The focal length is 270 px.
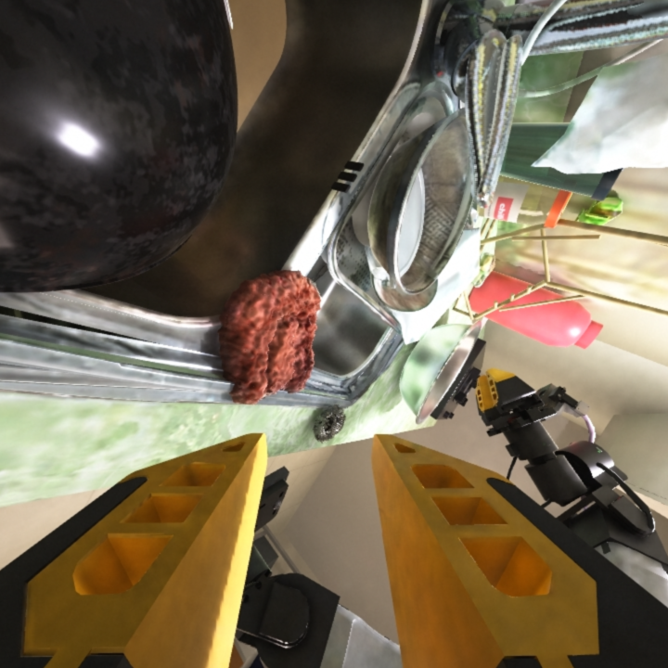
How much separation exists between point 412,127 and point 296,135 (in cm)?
13.9

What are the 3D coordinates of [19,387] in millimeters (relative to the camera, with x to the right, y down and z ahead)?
(-154, 26, 128)

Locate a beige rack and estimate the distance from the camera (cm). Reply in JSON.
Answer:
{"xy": [490, 239], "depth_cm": 53.2}

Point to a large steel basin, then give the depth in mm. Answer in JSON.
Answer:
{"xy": [426, 373], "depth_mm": 530}

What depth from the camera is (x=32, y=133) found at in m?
0.086

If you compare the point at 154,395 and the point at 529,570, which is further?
the point at 154,395

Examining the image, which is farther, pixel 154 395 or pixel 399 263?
pixel 399 263

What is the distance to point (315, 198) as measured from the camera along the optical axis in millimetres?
256

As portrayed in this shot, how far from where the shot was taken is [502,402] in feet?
1.398

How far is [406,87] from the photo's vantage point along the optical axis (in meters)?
0.254

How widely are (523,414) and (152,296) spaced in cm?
50.9

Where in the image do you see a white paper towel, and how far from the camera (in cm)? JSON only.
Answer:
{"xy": [637, 115], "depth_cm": 24.8}

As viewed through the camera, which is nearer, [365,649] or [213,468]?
[213,468]

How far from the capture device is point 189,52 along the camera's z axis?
0.417 feet

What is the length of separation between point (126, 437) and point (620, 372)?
1.398 meters

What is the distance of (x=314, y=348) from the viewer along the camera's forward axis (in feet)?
1.616

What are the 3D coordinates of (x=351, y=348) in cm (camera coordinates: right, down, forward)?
(3.2, 2.8, 51.4)

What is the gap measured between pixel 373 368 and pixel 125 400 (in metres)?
0.393

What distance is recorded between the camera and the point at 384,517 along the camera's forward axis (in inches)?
3.09

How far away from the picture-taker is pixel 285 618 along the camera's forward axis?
221 mm

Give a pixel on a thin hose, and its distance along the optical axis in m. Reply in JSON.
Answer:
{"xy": [520, 93], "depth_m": 0.296}
